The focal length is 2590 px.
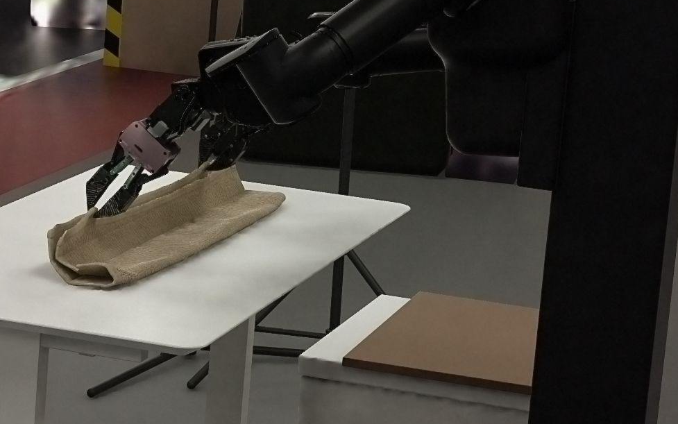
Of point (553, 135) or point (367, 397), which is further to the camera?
point (367, 397)

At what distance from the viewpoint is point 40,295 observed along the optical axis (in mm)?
3831

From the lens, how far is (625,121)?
385.5 cm

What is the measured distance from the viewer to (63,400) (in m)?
6.12

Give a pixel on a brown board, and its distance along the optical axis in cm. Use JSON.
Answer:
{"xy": [491, 331], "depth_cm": 522.5}

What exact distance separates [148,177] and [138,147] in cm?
5.2

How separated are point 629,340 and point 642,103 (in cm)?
36.1

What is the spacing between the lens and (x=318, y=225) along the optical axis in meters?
4.48

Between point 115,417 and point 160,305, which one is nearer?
point 160,305

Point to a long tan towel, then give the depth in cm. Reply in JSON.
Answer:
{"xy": [139, 252], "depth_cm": 412.1}

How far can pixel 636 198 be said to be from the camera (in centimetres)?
387.0

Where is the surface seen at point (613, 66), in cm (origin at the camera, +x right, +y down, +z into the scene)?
(40.6, -21.5, 384.6)

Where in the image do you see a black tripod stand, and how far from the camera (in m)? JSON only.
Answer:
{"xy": [113, 383], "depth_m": 6.219}

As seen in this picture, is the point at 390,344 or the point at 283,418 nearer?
the point at 390,344

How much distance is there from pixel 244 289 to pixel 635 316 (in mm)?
597

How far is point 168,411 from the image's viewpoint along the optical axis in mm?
6091

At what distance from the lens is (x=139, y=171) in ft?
13.06

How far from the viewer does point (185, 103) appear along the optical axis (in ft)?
12.80

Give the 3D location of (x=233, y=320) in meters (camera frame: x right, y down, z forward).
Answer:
(-0.154, 0.158, 3.783)

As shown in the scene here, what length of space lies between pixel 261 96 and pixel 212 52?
26.0 cm
